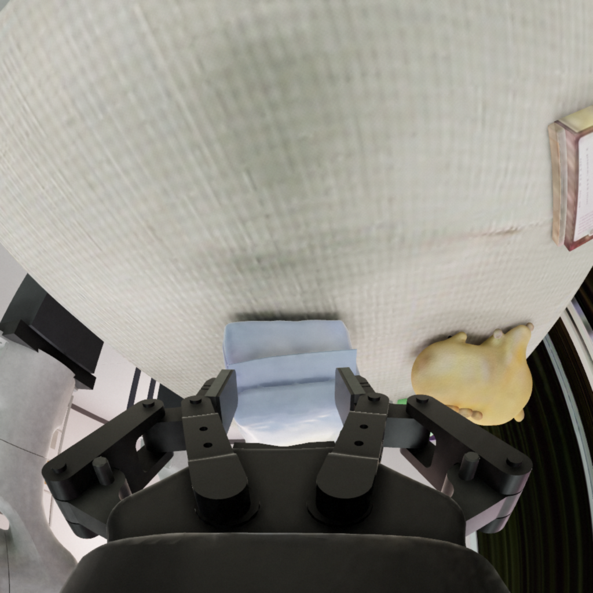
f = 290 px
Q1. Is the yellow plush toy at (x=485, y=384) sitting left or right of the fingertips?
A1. right

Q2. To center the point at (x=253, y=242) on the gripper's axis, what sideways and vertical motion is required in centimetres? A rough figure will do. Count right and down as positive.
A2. [-2, -8]

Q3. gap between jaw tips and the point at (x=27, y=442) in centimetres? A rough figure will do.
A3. 38

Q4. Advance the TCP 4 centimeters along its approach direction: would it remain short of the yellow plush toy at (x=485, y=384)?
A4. yep

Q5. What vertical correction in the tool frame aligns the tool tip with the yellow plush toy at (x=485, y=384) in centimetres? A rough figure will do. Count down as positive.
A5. 6

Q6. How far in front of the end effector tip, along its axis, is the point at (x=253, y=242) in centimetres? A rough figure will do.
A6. 5

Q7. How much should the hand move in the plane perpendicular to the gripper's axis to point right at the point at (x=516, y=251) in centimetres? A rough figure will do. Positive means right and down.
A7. [19, -8]

